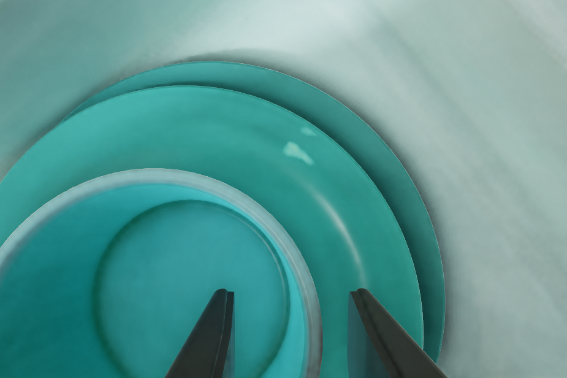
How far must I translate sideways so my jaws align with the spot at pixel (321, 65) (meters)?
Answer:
right: 0.010
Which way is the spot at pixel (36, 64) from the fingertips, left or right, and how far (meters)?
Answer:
left: 0.045
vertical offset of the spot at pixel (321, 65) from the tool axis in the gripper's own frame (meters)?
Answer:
up: 0.038
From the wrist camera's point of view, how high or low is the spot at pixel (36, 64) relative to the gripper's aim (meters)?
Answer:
up: 0.039
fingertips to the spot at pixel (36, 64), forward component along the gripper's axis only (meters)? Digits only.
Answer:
0.022
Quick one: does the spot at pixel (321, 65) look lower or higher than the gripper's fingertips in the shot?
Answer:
higher
